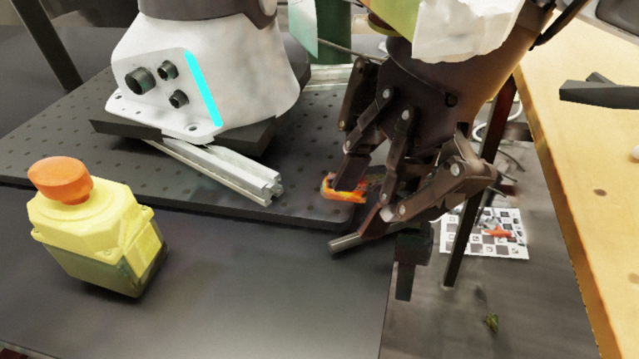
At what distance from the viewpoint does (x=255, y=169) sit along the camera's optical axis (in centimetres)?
34.7

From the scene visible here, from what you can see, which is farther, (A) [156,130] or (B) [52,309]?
(A) [156,130]

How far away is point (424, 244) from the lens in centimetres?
36.4

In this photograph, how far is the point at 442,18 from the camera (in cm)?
10.5

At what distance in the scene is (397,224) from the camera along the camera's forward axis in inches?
12.78

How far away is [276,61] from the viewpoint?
0.376 metres

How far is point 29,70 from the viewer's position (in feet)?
2.197

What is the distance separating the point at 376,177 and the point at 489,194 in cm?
133.8

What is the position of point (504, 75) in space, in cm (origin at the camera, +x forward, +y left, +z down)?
(20.1, -10.1, -5.7)

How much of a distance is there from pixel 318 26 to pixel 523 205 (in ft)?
4.135

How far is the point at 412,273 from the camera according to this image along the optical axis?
1.374ft

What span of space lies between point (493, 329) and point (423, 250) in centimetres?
89.1

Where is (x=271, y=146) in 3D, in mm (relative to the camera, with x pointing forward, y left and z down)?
(414, 54, -37)

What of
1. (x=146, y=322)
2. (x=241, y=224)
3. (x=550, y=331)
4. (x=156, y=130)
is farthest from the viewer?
(x=550, y=331)

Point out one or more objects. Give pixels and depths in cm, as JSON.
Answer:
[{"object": "grey rod", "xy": [354, 241], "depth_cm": 31.4}, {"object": "emergency stop button", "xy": [118, 248], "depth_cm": 26.4}]

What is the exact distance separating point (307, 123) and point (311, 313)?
0.768 feet

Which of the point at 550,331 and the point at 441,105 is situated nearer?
the point at 441,105

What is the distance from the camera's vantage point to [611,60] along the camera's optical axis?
1.450ft
